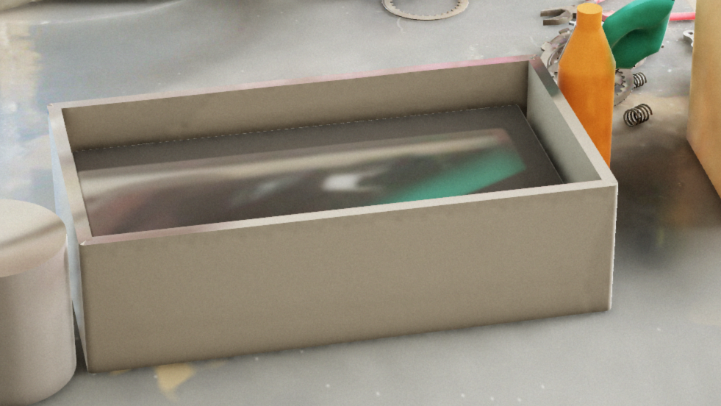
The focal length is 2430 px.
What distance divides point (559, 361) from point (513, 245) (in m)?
0.125

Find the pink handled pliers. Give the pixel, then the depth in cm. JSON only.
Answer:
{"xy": [568, 12], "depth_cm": 309.9}

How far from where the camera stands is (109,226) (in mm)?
2456

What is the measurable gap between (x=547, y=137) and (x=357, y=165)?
21.8 centimetres

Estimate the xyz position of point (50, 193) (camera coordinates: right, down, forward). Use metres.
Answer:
(-0.348, -0.010, 2.720)

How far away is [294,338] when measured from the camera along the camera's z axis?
243.9 cm

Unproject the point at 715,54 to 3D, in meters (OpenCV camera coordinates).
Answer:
(0.391, -0.164, 2.674)

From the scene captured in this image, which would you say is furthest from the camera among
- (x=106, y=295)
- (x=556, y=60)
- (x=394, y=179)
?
(x=556, y=60)

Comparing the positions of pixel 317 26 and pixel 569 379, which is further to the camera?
pixel 317 26

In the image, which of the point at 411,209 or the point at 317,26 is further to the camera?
the point at 317,26

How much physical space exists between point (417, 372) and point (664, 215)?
0.414 metres

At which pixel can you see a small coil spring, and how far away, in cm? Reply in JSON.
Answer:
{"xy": [638, 113], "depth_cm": 286.5}

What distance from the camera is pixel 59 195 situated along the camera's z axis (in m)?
2.545

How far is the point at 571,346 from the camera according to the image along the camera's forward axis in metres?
2.448

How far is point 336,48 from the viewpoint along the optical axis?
3.033m

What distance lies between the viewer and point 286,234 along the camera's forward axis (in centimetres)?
237.6

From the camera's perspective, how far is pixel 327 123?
8.710 ft

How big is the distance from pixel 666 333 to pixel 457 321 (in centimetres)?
21.3

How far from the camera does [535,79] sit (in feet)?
8.697
